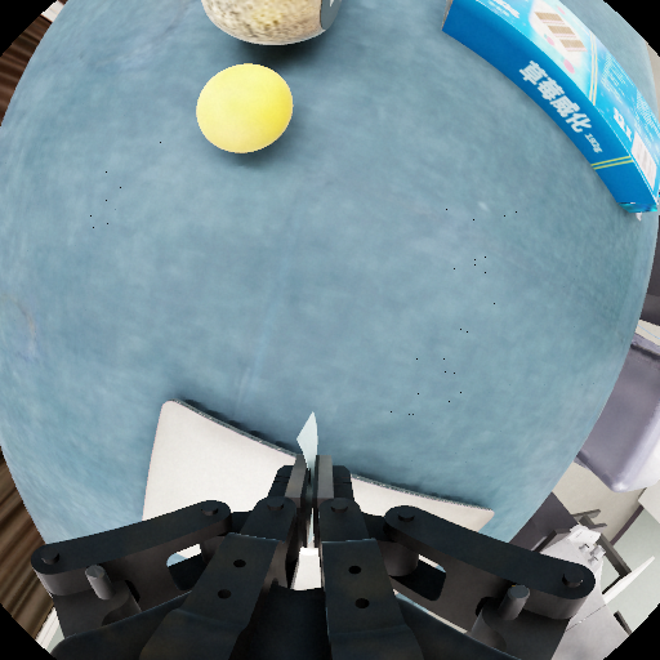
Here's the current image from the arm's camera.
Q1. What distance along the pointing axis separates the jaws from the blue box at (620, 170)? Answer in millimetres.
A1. around 12 millimetres

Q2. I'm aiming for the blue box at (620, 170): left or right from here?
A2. right

